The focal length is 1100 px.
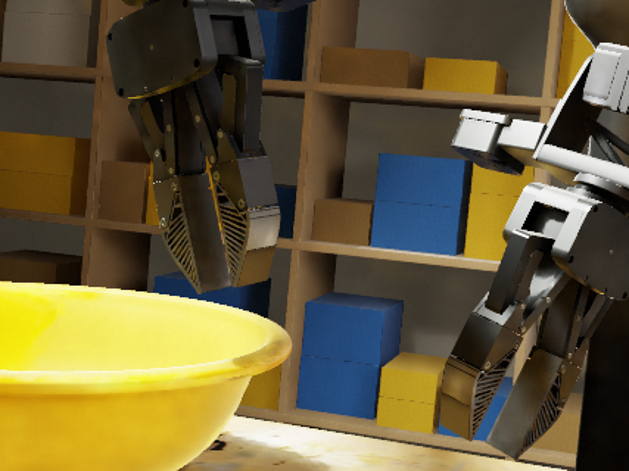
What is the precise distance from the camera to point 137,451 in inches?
25.84

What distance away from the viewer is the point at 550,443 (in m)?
2.54

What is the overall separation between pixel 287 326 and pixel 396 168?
460 millimetres

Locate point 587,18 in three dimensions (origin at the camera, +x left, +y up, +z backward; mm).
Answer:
(-252, 201, -1022)

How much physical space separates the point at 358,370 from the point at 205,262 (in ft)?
6.73

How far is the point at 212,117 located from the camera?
0.65 metres

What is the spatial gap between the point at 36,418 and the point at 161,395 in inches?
2.92

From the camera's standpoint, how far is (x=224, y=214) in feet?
2.11

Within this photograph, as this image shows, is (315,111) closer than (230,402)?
No

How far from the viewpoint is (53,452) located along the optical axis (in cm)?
62.5

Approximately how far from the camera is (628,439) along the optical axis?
121.7 centimetres

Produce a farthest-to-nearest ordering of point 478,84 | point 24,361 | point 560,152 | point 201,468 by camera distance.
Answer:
point 478,84 → point 24,361 → point 201,468 → point 560,152

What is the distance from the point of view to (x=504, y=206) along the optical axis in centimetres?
256.6

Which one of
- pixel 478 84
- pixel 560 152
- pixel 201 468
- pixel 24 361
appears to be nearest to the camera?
pixel 560 152

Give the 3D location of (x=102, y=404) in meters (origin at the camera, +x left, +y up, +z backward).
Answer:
(0.121, -0.096, -0.624)

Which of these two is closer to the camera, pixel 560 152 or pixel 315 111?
pixel 560 152

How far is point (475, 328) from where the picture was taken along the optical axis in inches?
27.01

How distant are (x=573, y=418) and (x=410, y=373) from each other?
0.39 metres

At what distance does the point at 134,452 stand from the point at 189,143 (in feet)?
0.62

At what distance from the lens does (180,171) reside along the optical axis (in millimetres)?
668

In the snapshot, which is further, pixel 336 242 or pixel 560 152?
pixel 336 242

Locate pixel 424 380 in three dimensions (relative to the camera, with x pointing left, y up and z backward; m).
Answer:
(-0.260, -0.342, -2.601)

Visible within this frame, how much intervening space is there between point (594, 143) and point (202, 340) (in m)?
0.44
